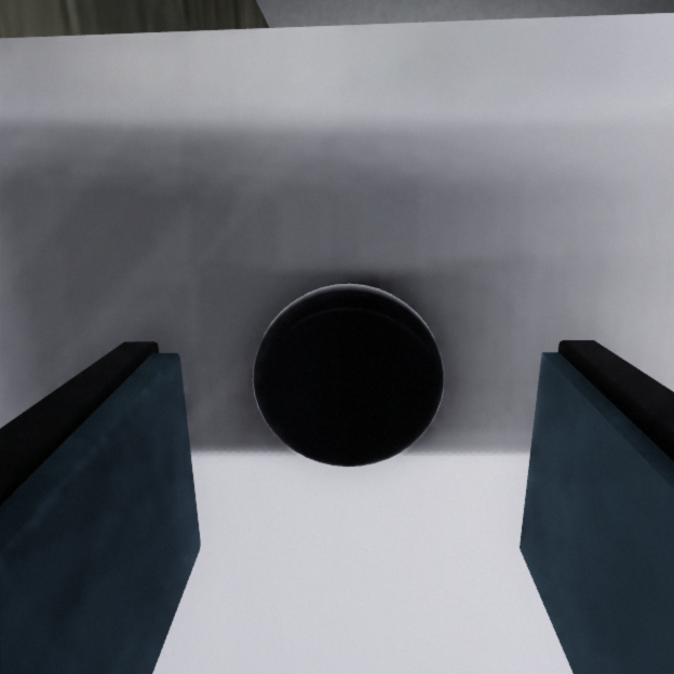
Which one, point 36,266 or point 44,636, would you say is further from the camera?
point 36,266

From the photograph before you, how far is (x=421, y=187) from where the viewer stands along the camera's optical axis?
0.087 m

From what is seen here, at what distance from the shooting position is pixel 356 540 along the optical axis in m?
0.109

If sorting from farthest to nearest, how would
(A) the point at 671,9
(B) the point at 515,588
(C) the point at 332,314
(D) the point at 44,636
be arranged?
(A) the point at 671,9
(B) the point at 515,588
(C) the point at 332,314
(D) the point at 44,636

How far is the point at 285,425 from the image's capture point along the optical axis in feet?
0.299

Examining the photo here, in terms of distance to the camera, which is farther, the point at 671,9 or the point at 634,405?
the point at 671,9

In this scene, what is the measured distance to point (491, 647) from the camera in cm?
11.7

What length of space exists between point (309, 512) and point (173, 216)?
61 millimetres

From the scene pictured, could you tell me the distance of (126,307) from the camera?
9.5 centimetres

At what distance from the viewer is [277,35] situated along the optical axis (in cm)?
8.1

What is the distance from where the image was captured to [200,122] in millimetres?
85

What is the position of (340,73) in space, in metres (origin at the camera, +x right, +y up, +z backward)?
(0.001, 0.040, -0.082)

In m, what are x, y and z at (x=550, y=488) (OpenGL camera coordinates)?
(0.024, -0.017, -0.061)

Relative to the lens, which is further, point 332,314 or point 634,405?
point 332,314

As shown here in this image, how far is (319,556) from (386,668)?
0.109 ft

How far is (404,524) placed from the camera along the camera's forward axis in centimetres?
10.8

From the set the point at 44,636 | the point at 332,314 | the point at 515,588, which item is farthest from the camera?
the point at 515,588

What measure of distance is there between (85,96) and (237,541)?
85 millimetres

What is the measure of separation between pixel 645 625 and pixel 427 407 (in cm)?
5.0

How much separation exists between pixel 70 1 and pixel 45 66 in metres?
0.910

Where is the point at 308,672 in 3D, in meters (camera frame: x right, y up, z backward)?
(-0.006, -0.075, -0.121)

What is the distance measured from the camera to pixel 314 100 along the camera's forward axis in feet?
0.274

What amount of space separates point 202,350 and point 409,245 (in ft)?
0.134
